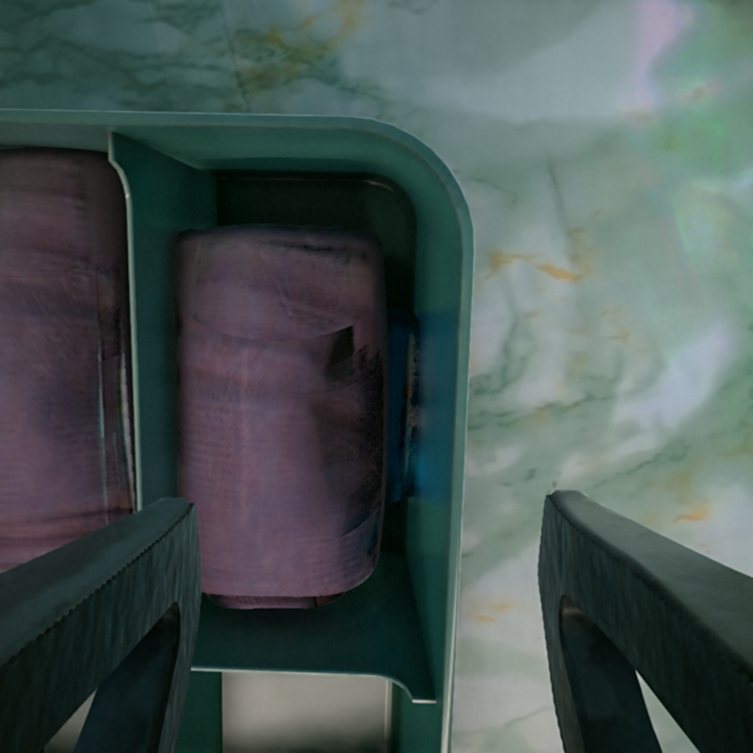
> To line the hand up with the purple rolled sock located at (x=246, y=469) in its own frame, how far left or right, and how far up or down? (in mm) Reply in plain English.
The sideways and vertical offset from the gripper's axis to the purple rolled sock located at (x=246, y=469) is 27 mm left and 31 mm down.
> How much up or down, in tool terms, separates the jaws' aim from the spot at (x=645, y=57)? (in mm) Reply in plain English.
The gripper-frame vertical offset from the gripper line to the spot at (x=645, y=57) comes out to 46 mm up.
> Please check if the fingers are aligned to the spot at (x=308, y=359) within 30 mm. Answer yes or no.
Yes
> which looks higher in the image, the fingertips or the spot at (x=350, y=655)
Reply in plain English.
In the image, the fingertips appear higher than the spot at (x=350, y=655).
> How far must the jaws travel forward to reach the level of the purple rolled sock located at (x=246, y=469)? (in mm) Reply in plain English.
Ignoring sideways offset, the purple rolled sock located at (x=246, y=469) is ahead of the fingertips along the gripper's pointing direction by 71 mm.
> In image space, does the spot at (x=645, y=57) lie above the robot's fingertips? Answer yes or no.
Yes.
